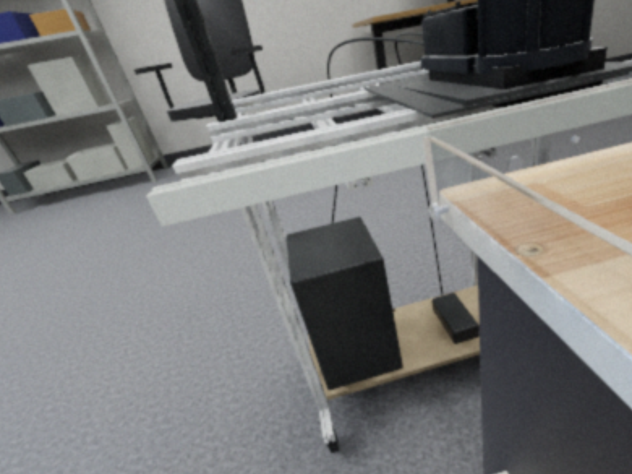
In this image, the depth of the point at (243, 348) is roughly 1104 mm.
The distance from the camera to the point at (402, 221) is 1611 mm.
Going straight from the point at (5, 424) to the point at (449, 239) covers 1382 mm.
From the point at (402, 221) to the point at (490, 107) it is 1293 mm.
